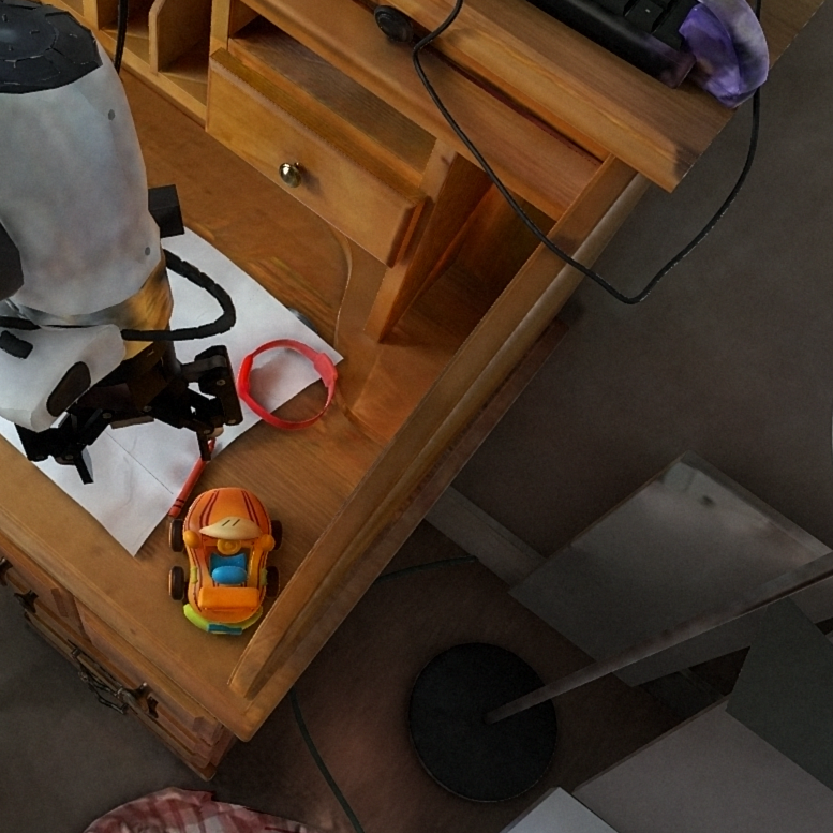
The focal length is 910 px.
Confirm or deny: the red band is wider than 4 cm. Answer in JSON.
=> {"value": true}
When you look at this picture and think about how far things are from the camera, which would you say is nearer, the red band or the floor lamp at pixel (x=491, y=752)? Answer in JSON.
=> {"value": "red band"}
